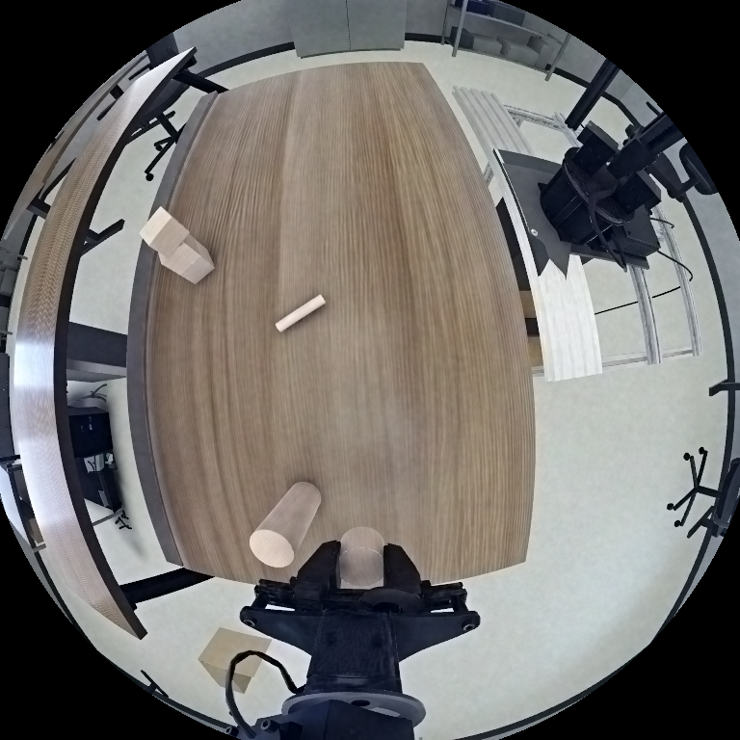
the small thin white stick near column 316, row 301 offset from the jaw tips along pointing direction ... 6.1 cm.
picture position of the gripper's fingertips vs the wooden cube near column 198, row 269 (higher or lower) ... Lower.
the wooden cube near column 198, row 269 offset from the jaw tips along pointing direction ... 5.3 cm.
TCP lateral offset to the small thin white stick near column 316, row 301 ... 4.1 cm left.
